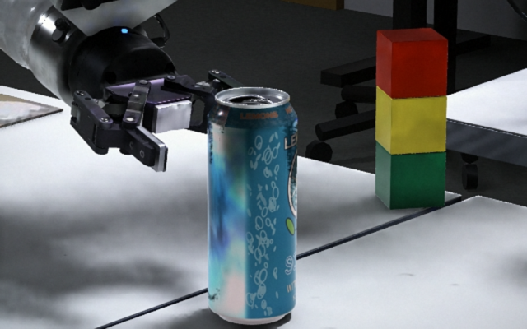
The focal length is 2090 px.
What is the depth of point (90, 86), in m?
1.637
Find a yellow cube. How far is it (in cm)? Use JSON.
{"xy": [406, 118], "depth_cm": 179.2}
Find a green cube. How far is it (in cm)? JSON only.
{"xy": [415, 170], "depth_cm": 180.7}
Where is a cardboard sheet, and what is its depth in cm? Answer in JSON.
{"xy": [14, 106], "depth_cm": 214.4}
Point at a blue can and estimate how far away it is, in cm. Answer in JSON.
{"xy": [265, 141], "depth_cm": 149.2}
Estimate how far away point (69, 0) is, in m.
1.609
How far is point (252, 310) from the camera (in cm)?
152.5
